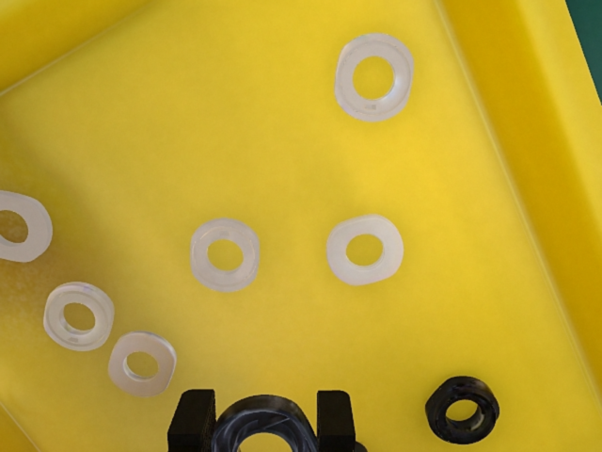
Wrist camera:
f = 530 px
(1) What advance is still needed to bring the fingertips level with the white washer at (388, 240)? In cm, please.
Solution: Around 6.1 centimeters forward.
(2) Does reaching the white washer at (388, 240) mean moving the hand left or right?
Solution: My answer: right.
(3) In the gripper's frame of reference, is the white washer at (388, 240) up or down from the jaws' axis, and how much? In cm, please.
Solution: It's 3.1 centimeters up in the gripper's frame.
